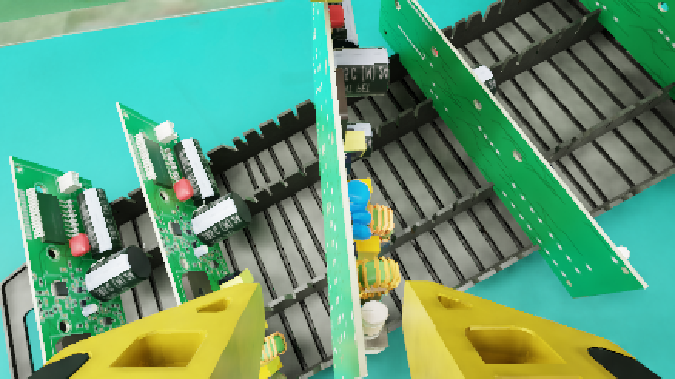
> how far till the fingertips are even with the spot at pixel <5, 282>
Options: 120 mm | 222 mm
120 mm
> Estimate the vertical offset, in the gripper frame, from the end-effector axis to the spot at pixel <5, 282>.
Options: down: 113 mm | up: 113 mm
down: 113 mm
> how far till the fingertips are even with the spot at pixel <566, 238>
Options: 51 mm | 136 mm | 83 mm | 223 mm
83 mm
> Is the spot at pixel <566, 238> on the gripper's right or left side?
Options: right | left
right
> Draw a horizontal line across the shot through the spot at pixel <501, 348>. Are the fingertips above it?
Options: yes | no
yes
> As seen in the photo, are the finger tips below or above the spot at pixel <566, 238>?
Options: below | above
below
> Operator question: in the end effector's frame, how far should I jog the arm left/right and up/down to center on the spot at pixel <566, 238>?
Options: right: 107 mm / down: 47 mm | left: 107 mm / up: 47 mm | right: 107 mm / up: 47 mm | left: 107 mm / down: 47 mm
right: 107 mm / down: 47 mm
